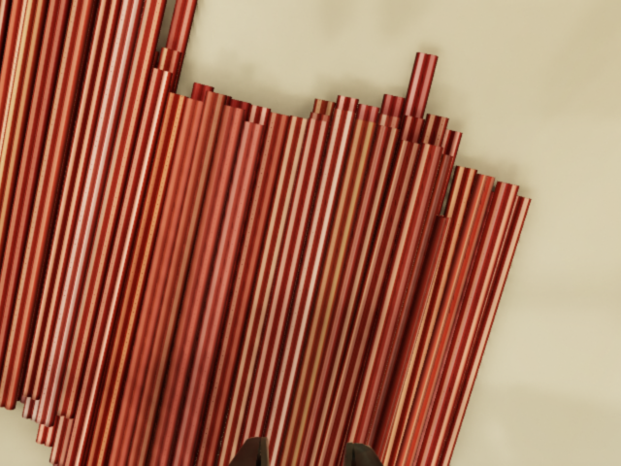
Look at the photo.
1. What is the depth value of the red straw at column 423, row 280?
162 millimetres from the camera.
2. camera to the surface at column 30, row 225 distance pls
About 166 millimetres.
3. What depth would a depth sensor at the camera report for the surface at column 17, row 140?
About 162 millimetres.
